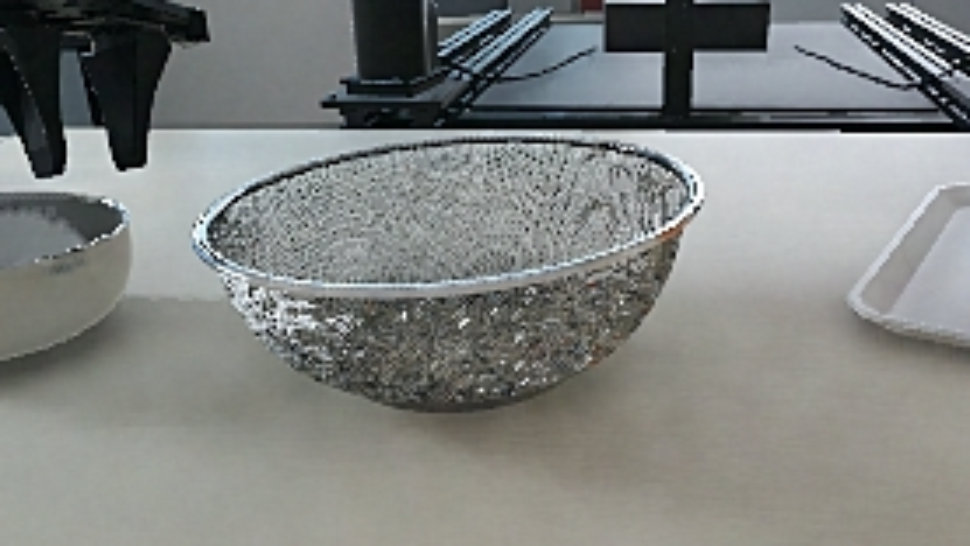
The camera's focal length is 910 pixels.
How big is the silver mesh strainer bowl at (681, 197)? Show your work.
Physical span ≈ 17.2 cm
Opposite edges: (217, 273), (672, 273)
Span in the image = 672 − 217 = 455 px
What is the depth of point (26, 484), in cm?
33.9
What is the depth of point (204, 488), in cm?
33.3
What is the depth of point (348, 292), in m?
0.305
